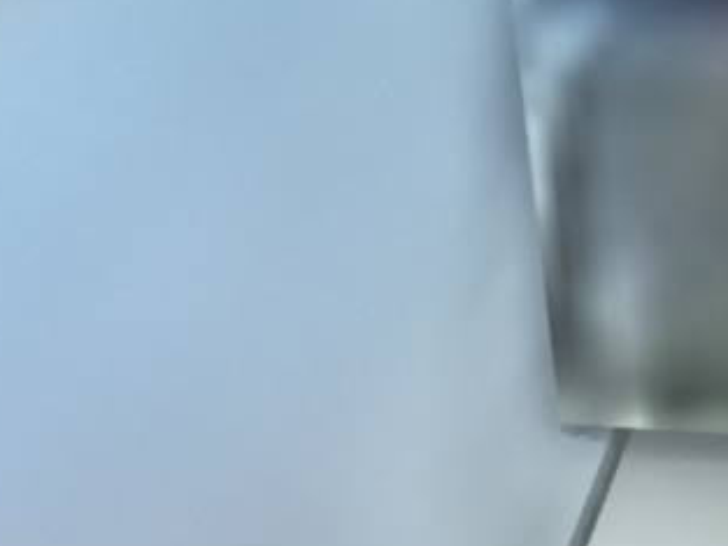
the small gray plate at x=643, y=103 distance from viewpoint:
25.3 centimeters
the point at x=617, y=63 camera depth:
25.5 centimeters
the point at x=575, y=256 depth value:
24.7 centimeters
depth reading for the point at x=654, y=400:
24.0 centimeters
the point at x=647, y=98 camera depth:
25.3 centimeters
estimated depth of the point at x=568, y=112:
25.4 centimeters
